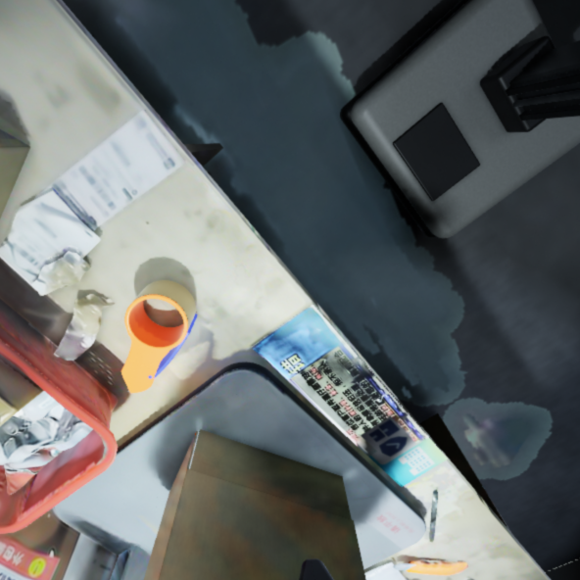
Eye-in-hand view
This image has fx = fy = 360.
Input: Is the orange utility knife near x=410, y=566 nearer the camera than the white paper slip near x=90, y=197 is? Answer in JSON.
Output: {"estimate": false}
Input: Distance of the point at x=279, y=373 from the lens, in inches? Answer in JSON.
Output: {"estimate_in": 22.2}
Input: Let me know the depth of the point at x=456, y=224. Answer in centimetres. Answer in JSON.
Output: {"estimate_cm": 105.1}
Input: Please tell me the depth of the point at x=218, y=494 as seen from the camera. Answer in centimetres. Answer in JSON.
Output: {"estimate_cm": 48.3}
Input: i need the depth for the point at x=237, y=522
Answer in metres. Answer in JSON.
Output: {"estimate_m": 0.461}
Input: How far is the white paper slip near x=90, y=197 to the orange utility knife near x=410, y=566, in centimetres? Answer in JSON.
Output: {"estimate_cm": 87.0}
